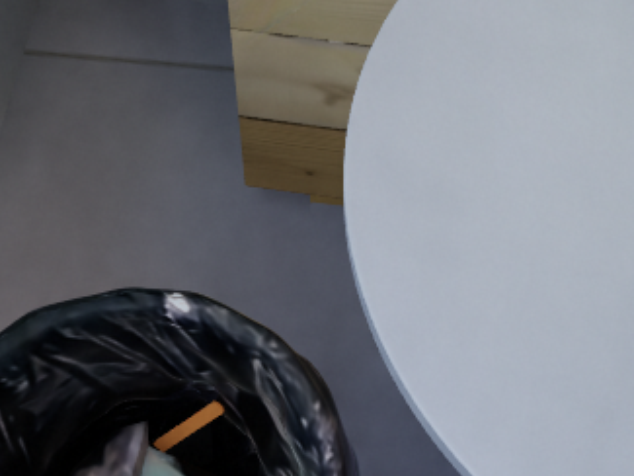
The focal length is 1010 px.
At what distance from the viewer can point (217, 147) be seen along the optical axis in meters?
0.934

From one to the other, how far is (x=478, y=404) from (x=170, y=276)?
521 mm

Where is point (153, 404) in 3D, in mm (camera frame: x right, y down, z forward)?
(-113, 116, 709)

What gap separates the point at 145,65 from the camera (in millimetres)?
975

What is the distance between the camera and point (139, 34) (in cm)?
99.2

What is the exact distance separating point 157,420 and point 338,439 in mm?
224

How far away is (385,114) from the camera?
454 millimetres

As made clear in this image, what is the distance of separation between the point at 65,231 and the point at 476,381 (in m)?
0.577

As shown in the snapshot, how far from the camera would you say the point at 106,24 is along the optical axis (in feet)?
3.271

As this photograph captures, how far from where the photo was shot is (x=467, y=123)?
45.1 cm

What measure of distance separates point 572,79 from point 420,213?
0.102m

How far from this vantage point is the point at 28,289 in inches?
34.36

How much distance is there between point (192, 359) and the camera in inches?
24.23

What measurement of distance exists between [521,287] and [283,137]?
417 millimetres

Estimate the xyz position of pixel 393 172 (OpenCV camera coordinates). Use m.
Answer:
(0.033, -0.028, 0.440)

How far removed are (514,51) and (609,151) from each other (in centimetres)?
6.6

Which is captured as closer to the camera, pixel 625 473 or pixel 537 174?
pixel 625 473

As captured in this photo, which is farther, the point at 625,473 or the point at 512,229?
the point at 512,229

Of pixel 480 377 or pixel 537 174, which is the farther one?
pixel 537 174

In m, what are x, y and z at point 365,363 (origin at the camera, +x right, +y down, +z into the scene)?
(0.041, 0.105, 0.839)

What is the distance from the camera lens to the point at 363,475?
79.7 centimetres
